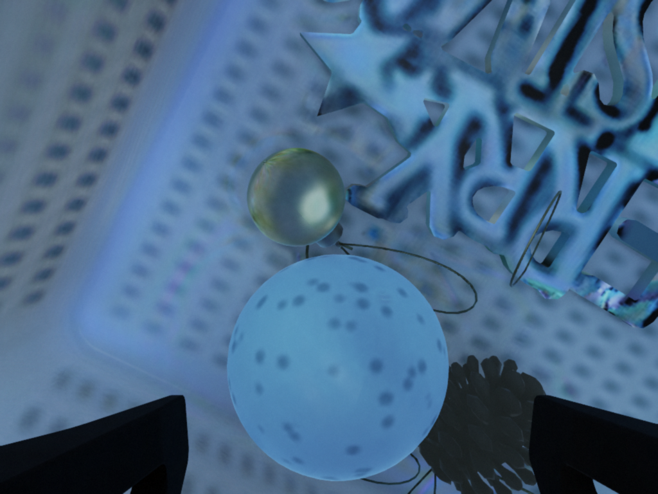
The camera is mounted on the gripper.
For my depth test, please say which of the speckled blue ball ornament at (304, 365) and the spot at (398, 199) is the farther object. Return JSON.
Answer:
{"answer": "spot at (398, 199)"}
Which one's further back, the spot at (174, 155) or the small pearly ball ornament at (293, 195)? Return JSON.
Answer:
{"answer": "spot at (174, 155)"}
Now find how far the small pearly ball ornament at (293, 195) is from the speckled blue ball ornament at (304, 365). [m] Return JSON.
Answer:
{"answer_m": 0.044}
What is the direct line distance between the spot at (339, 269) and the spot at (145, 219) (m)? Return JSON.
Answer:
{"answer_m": 0.069}
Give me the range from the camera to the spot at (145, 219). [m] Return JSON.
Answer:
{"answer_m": 0.173}
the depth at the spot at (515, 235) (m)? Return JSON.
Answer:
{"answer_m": 0.172}
